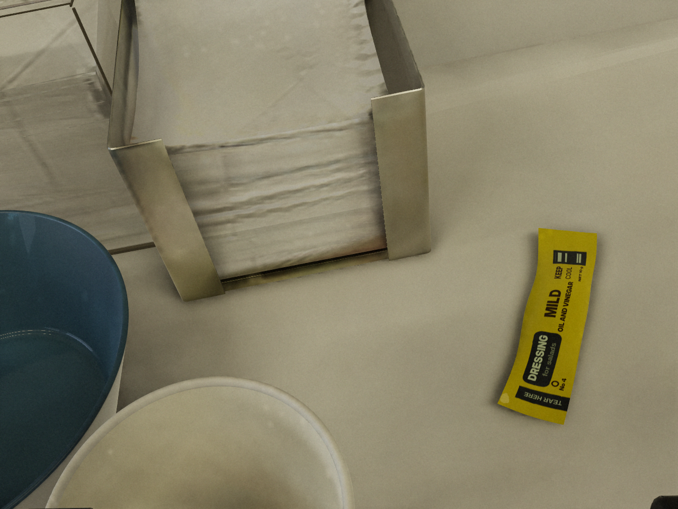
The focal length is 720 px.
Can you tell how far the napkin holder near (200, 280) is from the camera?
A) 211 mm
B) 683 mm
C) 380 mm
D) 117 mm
C)
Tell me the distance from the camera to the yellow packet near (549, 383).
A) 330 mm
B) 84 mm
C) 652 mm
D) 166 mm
A)
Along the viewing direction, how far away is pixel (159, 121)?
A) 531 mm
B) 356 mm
B)
